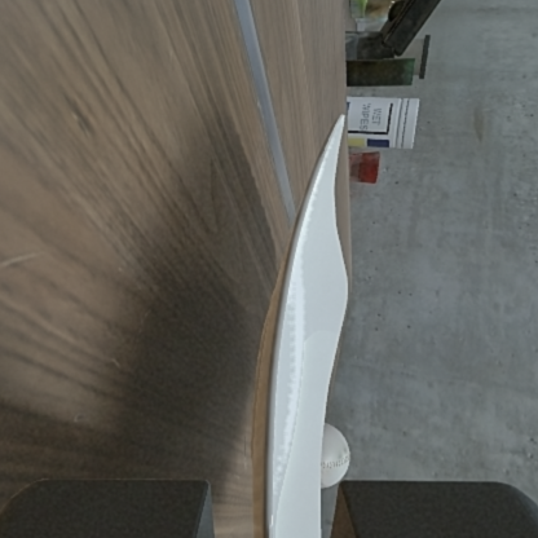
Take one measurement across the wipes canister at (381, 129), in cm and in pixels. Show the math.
Physical span ≈ 10.1 cm
Edge pixels: (381, 147), (382, 98)
Span in pixels = sqrt((382 - 381)^2 + (147 - 98)^2) = 49 px
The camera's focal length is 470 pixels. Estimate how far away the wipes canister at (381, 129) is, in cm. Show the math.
Distance = focal length * physical span / span in pixels = 470 * 10.1 / 49 = 96.9 cm
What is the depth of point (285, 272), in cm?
14.5
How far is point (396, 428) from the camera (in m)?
0.942
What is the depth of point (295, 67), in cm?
35.8
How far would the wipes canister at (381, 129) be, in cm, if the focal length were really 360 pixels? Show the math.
Distance = focal length * physical span / span in pixels = 360 * 10.1 / 49 = 74.2 cm
